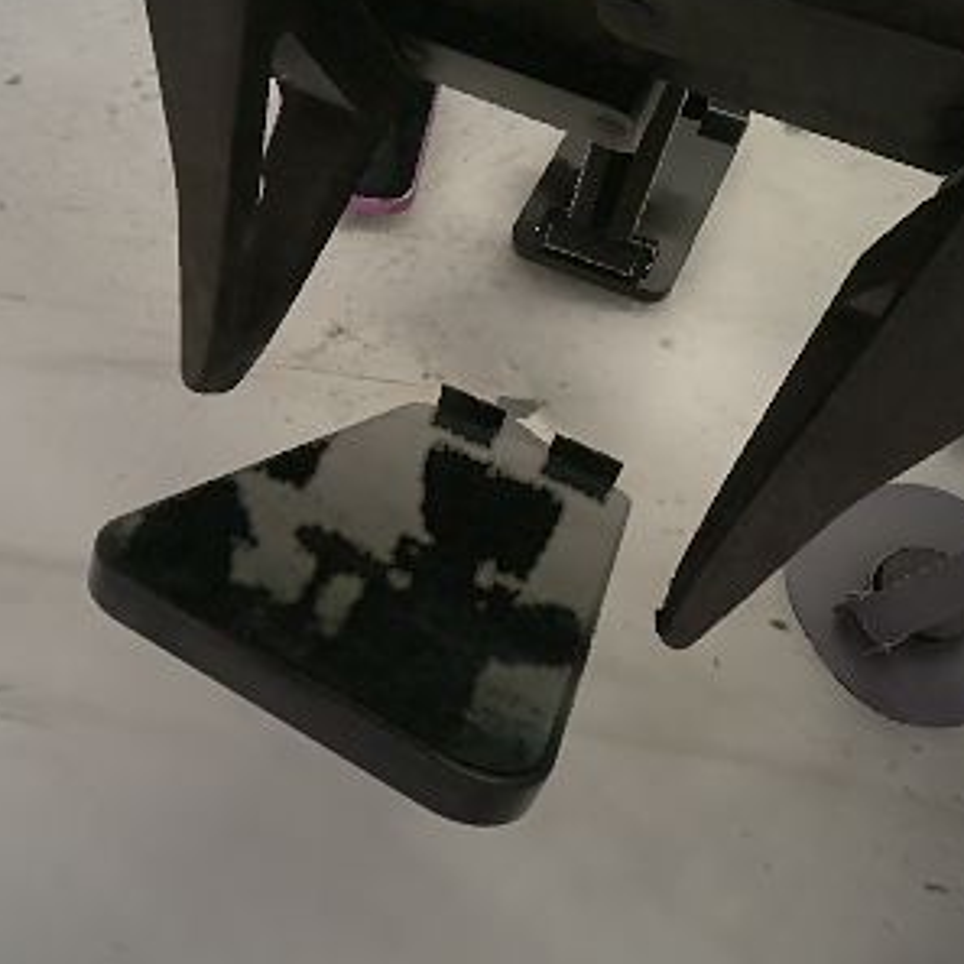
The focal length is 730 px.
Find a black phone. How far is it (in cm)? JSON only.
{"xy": [430, 676], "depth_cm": 9.8}
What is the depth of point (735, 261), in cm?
31.0
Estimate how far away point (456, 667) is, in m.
0.102
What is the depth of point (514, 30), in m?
0.127
